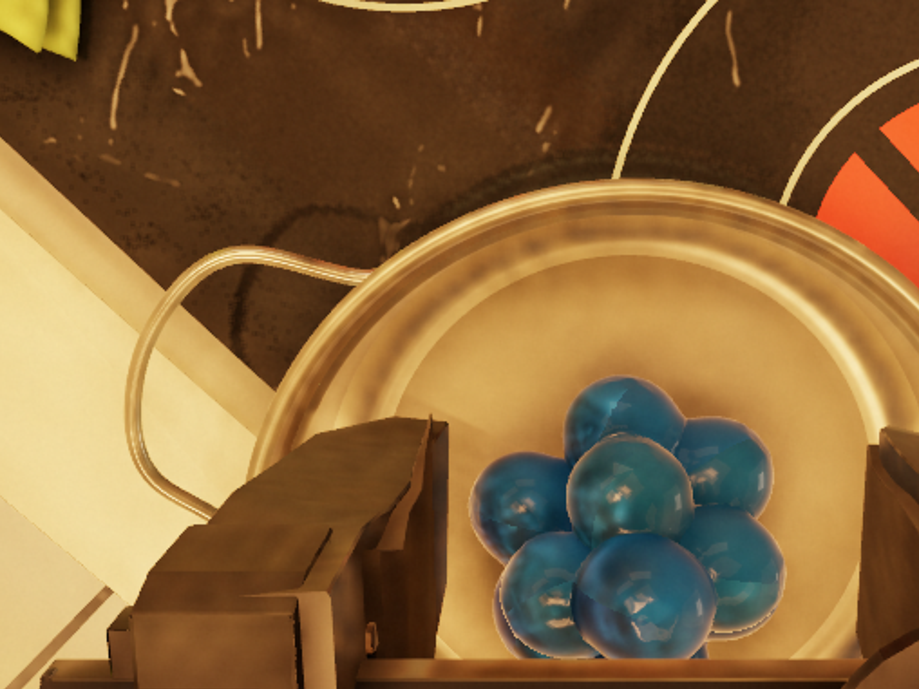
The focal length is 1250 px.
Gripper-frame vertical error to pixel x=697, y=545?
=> down: 0.01m
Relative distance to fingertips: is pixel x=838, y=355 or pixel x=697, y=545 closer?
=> pixel x=697, y=545
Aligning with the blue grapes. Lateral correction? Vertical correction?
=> right: 0.00m, down: 0.01m
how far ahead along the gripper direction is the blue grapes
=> approximately 0.01m
